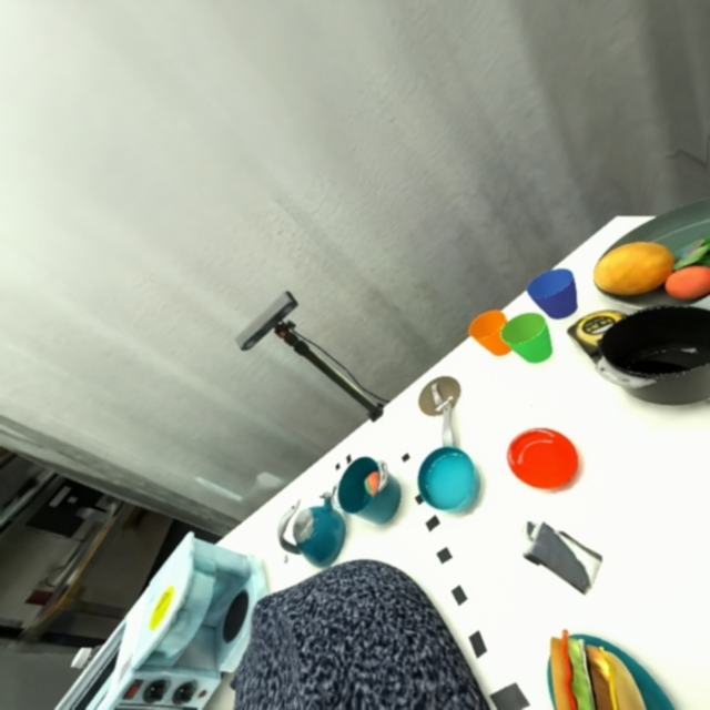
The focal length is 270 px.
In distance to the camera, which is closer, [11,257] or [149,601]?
[149,601]

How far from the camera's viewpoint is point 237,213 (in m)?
0.870

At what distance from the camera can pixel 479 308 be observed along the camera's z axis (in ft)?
3.701

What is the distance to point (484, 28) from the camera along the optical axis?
29.41 inches

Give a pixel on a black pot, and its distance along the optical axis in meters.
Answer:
(642, 364), 0.408 meters

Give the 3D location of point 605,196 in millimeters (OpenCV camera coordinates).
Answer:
(934, -590, 1003)

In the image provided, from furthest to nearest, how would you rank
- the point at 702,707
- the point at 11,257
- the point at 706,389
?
the point at 11,257
the point at 706,389
the point at 702,707

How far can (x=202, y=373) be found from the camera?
1113 millimetres

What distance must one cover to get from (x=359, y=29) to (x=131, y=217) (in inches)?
33.00

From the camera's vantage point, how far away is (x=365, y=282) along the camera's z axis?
1.036m

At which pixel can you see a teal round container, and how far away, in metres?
(454, 489), 0.483 metres

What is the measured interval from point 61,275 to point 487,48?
1473 millimetres

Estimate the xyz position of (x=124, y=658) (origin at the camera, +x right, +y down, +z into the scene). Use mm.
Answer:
(-433, 571, 506)

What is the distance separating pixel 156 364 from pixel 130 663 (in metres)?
0.864

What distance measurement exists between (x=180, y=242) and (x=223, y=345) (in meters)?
0.385

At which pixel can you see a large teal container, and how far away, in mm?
[379, 513], 513 mm

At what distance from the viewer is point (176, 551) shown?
618mm

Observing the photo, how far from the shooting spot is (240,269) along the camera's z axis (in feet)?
3.117

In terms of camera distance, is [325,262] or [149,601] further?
[325,262]

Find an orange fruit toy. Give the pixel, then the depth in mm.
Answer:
(616, 276), 454 mm

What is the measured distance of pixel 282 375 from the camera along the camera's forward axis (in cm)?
117.2

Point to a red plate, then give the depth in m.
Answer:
[554, 455], 0.409 m

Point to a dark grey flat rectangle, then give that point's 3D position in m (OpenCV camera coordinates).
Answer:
[577,563], at (0.271, 0.254, 0.328)
